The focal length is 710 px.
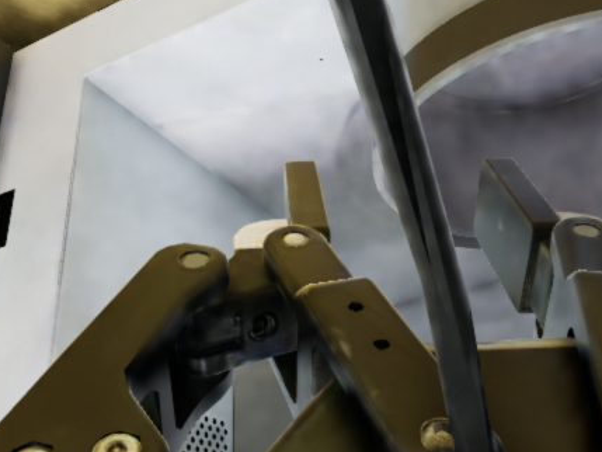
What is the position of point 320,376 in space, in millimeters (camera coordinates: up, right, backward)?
(-23, 3, -110)

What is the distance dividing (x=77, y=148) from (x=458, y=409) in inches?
8.73

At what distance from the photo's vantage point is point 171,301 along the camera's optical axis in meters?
0.112

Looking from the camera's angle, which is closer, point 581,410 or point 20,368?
point 581,410

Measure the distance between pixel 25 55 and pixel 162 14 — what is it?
0.074 meters

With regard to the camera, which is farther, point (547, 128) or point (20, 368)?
point (547, 128)

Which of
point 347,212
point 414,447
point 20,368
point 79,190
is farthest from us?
point 347,212

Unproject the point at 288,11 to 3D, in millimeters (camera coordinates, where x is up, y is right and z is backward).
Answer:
(74, -4, -244)

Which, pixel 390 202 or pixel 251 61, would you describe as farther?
pixel 251 61

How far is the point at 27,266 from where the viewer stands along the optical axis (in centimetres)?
24.4

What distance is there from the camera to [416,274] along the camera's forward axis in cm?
46.3

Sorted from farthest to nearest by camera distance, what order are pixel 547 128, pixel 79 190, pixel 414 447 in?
pixel 547 128 → pixel 79 190 → pixel 414 447

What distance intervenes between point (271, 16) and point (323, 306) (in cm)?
16.7

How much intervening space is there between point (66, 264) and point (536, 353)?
17.6 cm

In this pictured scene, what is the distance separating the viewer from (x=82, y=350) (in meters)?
0.101

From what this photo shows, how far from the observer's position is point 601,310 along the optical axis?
102 millimetres

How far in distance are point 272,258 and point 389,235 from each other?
28.9 cm

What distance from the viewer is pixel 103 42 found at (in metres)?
0.273

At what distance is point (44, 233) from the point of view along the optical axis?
0.806ft

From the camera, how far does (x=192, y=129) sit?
30.6 centimetres

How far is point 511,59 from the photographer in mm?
266

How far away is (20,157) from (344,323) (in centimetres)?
20.9

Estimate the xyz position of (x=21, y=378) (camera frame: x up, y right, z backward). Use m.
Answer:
(-0.048, -0.088, -0.224)
